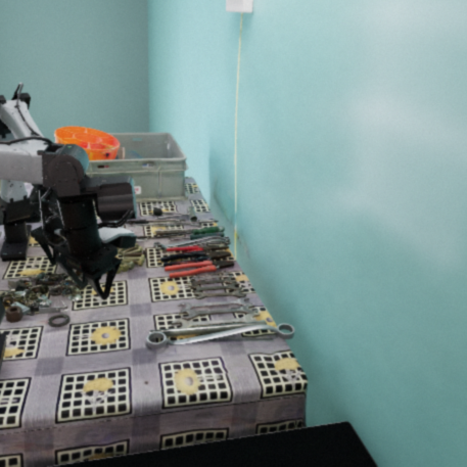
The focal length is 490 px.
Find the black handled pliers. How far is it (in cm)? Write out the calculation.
Location: (219, 254)
Edges: (160, 261), (230, 252)
Apparent size = sqrt((230 - 160)**2 + (261 - 252)**2) = 71 px
Actual size ~ 21.2 cm
Distance = focal length * actual size / apparent size = 490 * 21.2 / 71 = 146.3 cm
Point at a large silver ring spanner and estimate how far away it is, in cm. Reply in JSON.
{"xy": [231, 332], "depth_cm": 108.1}
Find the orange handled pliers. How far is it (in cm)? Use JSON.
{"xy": [207, 268], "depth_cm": 135.8}
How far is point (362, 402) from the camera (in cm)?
95.2
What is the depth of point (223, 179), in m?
1.876
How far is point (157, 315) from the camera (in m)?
1.168
